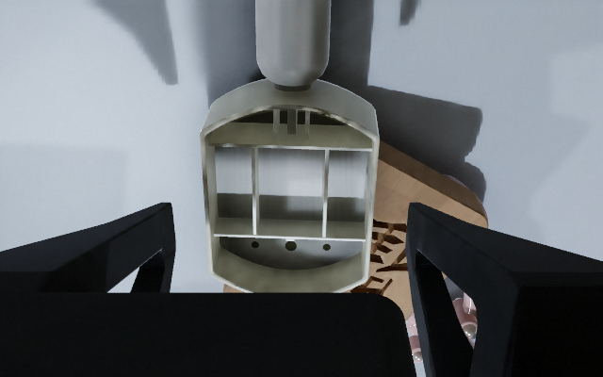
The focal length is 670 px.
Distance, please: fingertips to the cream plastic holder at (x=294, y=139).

About 0.023 m.

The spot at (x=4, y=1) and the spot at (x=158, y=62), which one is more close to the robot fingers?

The spot at (x=158, y=62).

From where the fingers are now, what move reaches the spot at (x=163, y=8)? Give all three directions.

Left 0.033 m, then up 0.050 m, then forward 0.026 m.

